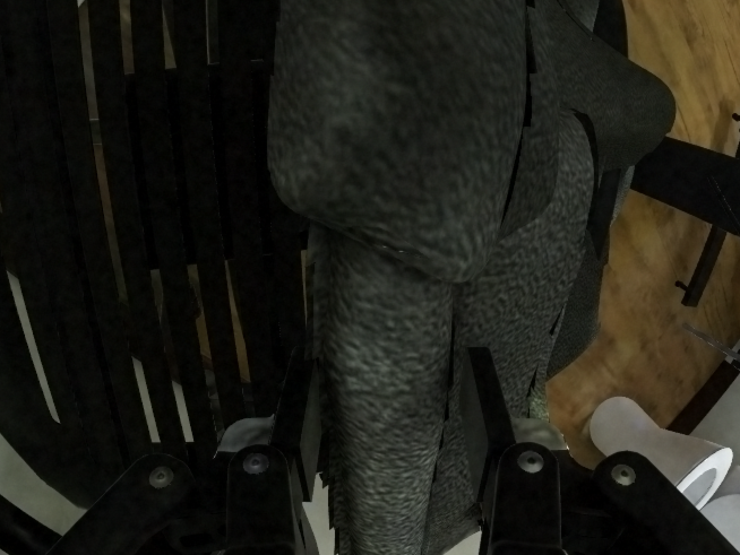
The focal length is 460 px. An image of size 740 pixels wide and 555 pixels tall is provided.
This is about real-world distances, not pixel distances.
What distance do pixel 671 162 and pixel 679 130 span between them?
0.674 m

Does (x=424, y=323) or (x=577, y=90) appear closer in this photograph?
(x=424, y=323)

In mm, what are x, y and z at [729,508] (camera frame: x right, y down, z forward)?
(1168, 766, 1046)

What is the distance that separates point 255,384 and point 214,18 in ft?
0.884

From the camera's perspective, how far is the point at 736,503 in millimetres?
1036

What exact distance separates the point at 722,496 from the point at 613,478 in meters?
1.665

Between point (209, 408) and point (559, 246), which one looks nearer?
point (559, 246)

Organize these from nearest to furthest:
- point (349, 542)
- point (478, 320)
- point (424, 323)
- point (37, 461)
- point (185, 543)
1. point (185, 543)
2. point (424, 323)
3. point (478, 320)
4. point (349, 542)
5. point (37, 461)

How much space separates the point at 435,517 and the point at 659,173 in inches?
19.55

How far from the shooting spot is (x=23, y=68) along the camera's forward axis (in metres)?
0.194

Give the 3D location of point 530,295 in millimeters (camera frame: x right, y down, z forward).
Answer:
(50, 6, 137)

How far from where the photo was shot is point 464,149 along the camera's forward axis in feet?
0.246

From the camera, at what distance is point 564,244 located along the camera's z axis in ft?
0.433

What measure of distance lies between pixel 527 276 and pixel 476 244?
4.9 cm

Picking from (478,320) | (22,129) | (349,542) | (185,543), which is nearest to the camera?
(185,543)

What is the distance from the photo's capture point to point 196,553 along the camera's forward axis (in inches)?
3.19

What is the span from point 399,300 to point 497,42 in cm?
5.5

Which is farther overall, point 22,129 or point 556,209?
point 22,129

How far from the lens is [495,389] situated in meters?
0.102

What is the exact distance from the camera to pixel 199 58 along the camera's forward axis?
22.5cm

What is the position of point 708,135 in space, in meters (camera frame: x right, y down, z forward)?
(0.919, -0.388, 0.971)

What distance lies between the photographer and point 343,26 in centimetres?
6.7

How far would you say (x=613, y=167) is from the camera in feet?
0.953
